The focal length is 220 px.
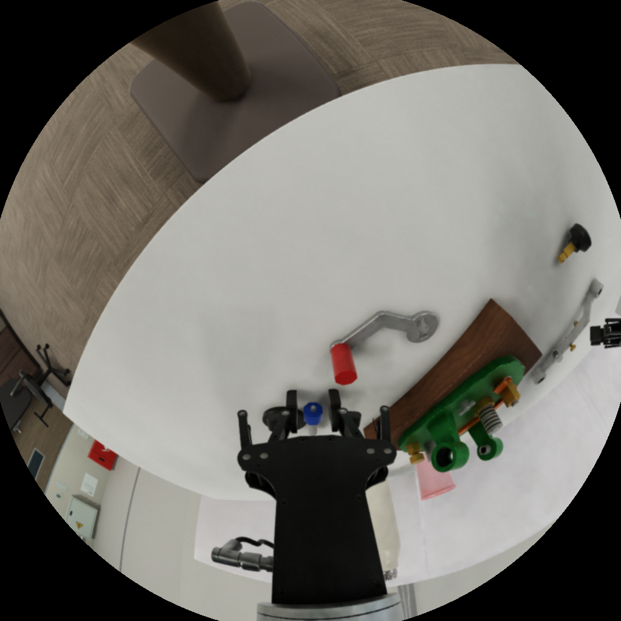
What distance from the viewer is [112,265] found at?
0.825 metres

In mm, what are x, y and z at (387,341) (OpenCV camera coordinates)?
(53, 22, 147)

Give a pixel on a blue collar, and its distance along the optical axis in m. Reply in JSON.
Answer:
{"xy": [315, 419], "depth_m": 0.169}

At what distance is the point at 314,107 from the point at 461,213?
0.556 m

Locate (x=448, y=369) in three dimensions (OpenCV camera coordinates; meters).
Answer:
(0.107, 0.045, 0.146)

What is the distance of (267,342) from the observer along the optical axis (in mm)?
143

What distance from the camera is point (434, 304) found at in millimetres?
132

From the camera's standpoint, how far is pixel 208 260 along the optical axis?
0.111 metres

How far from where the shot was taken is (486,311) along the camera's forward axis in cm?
12.9

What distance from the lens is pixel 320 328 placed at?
138 millimetres

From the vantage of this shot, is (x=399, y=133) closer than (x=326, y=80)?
Yes

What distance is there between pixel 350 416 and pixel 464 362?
3.63 inches

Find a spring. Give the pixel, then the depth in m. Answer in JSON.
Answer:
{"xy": [487, 414], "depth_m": 0.133}

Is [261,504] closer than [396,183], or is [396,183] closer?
[396,183]

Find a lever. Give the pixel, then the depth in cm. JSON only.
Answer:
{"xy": [537, 379], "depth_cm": 19.0}

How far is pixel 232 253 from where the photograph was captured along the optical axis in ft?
0.361

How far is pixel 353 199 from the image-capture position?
0.320ft

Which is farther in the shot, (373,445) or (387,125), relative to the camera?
(373,445)

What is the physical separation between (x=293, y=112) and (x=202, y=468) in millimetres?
822

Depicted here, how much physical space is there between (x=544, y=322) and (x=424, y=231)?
216mm
